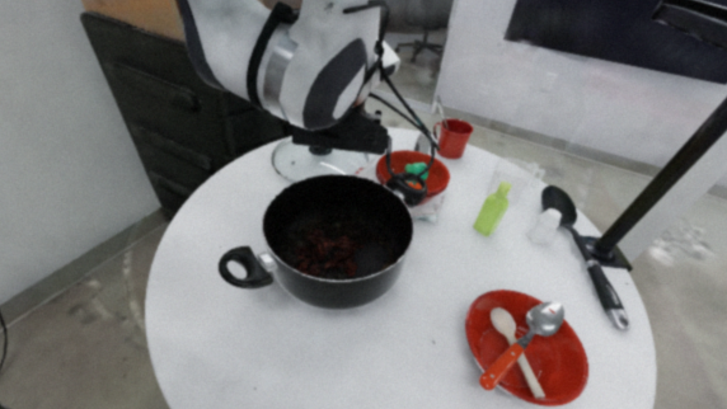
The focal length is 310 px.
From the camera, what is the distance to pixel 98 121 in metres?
1.179

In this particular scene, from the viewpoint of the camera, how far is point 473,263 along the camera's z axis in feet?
1.956

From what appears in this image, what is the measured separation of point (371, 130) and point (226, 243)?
0.353 m

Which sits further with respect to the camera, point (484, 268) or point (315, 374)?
point (484, 268)

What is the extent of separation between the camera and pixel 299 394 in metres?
0.402

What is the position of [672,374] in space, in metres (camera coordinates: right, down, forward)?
(1.207, 0.665, 1.199)

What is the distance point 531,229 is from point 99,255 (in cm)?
166.6

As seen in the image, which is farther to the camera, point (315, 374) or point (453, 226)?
point (453, 226)

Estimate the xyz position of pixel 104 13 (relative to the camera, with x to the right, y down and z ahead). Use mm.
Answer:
(-734, -539, 909)

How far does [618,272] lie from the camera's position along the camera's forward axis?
609 mm

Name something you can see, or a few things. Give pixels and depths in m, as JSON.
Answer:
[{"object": "red mug", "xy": [451, 149], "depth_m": 0.849}, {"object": "black serving spoon", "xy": [597, 276], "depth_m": 0.562}, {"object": "black cooking pot", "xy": [346, 296], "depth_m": 0.442}, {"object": "green bottle", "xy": [491, 219], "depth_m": 0.624}]

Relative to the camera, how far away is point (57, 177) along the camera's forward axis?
1.125 meters

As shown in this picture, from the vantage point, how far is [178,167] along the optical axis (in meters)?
1.107

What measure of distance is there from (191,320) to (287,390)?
0.612 feet

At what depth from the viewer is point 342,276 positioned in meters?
0.542

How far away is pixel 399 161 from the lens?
0.758 metres

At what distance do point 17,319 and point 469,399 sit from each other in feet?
5.381

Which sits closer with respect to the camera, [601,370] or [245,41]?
[245,41]
